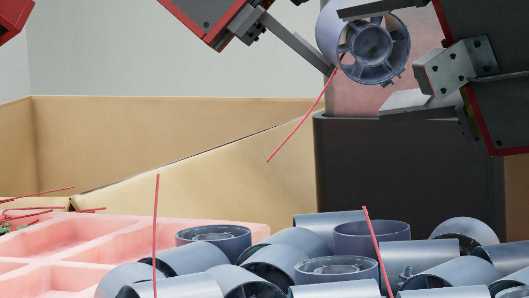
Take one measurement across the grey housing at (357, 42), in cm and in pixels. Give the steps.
Real span ≈ 7.1 cm
Endpoints: (315, 32), (409, 56)
Span in the image = √((409 − 315)² + (56 − 32)²) = 97 px
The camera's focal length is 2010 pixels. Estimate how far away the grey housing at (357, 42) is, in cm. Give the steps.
Depth = focal length × real span ÷ span in the image = 2010 × 7.1 ÷ 97 = 147.1 cm
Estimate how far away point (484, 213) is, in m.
1.622
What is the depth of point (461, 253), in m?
1.373
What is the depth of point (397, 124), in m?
1.638
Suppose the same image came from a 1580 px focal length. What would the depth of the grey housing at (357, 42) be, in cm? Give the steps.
Depth = focal length × real span ÷ span in the image = 1580 × 7.1 ÷ 97 = 115.6 cm
